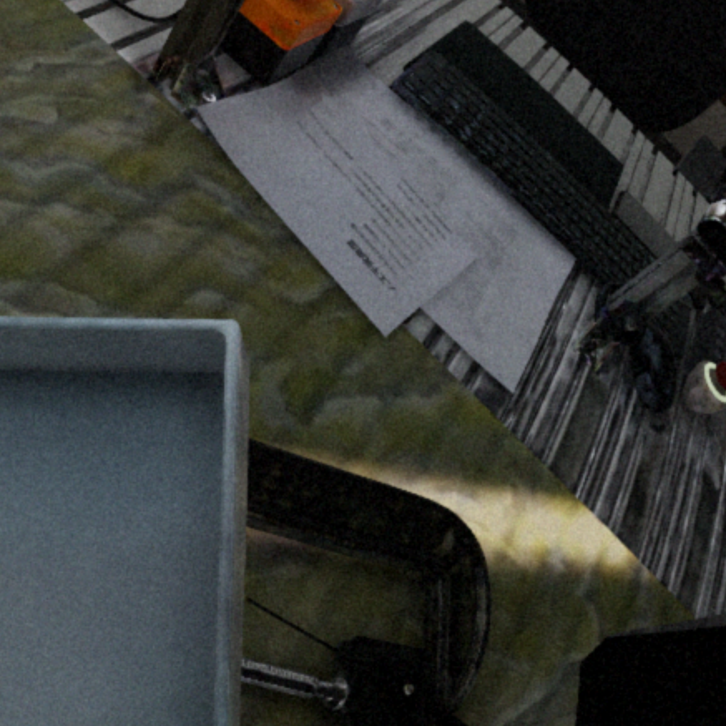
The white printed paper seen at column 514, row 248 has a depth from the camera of 0.686 meters.
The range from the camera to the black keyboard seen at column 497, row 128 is 0.753 meters.
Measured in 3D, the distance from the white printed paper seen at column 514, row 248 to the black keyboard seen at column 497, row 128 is 0.144 meters.
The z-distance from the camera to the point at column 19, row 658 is 0.116 meters.
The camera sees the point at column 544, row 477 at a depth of 0.569 meters.
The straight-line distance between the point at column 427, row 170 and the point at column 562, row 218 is 0.149 meters.
